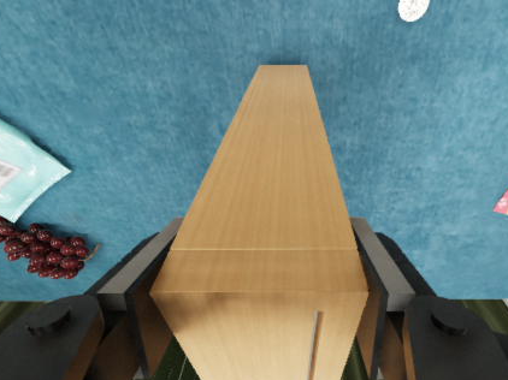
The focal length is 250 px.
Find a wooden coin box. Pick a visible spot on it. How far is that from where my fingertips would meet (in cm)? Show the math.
Where the fingertips would meet: pixel (269, 253), depth ~ 8.1 cm
Wooden coin box: pixel (260, 289), depth ~ 5.2 cm
Forward = object depth - fingertip depth = 5.2 - 8.1 = -2.9 cm
Right of the fingertips ~ 0.0 cm
Down from the fingertips ~ 0.1 cm
Total distance = sqrt(forward**2 + right**2 + down**2) = sqrt((-2.9)**2 + 0.0**2 + 0.1**2) = 2.9 cm
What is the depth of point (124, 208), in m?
0.360
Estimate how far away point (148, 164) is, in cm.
31.7
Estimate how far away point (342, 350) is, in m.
0.069
